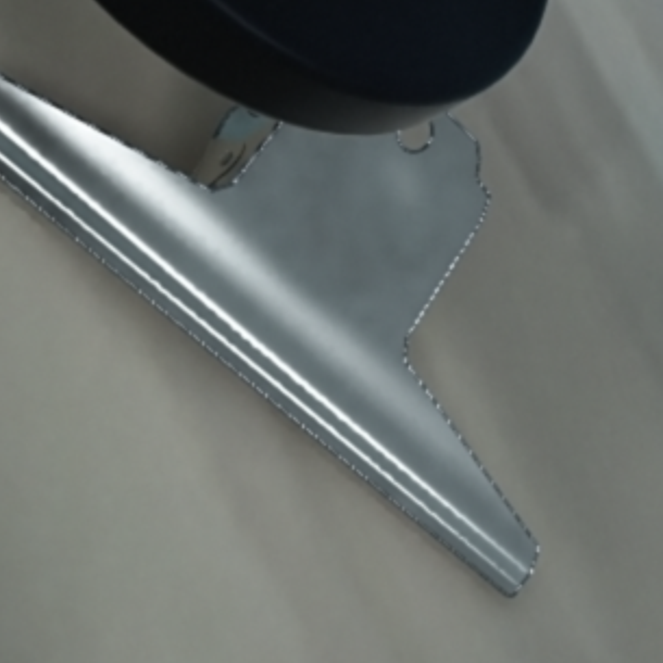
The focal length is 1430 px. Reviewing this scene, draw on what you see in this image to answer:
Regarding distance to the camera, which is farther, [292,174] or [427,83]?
[292,174]

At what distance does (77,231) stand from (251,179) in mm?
39

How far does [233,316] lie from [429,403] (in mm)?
52

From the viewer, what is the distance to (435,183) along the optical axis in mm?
322

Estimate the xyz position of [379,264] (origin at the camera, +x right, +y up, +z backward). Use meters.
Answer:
(0.011, 0.015, -0.318)

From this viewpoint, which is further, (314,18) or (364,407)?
(364,407)

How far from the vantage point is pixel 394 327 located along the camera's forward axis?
0.320m

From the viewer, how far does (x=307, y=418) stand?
0.316m

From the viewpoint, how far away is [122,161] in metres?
0.288

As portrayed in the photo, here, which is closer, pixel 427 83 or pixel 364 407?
pixel 427 83

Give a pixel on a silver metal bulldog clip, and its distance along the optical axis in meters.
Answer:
(355, 242), 0.315 meters

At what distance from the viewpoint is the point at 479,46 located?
0.243m

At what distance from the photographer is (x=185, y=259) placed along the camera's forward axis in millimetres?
297

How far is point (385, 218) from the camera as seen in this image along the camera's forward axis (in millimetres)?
318

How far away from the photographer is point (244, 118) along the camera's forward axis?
34.1cm

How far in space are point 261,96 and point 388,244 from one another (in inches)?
4.14

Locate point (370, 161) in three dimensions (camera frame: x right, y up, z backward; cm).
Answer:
(0.9, 3.7, -31.5)
